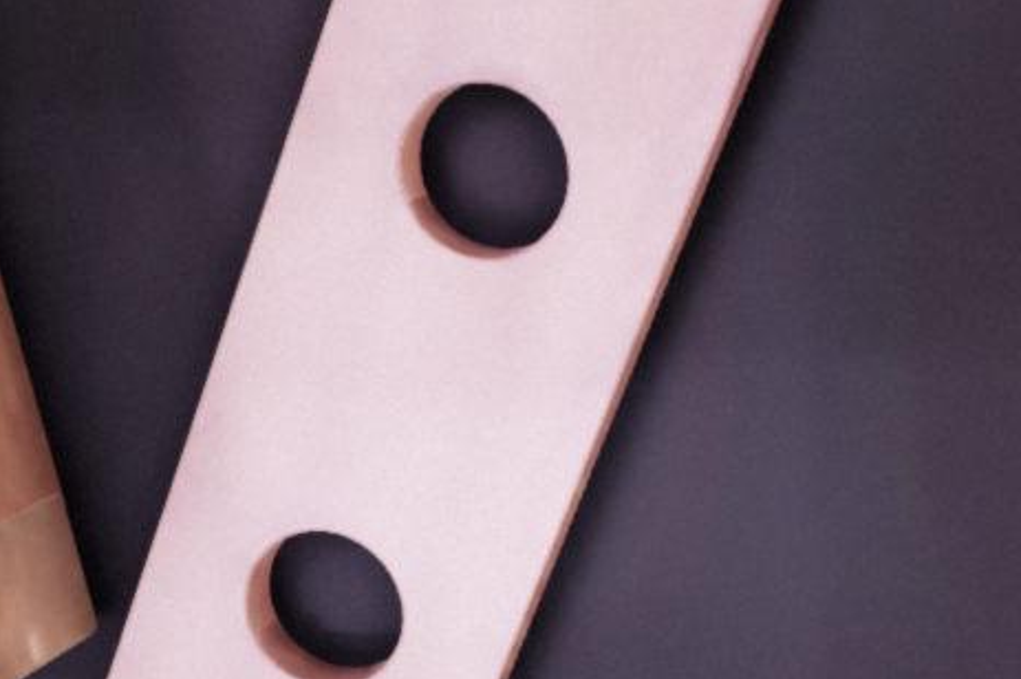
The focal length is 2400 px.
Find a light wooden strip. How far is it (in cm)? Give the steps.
Position in the image: (345, 397)
Edge pixels: (184, 447), (542, 590)
Size in pixels = sqrt((542 - 184)^2 + (590 - 447)^2) = 386 px
True size ≈ 2.9 cm
Depth = focal length * true size / size in pixels = 2400 * 2.9 / 386 = 18.0 cm
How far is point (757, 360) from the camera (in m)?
0.18
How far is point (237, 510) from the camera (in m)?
0.18
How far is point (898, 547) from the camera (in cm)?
18.1
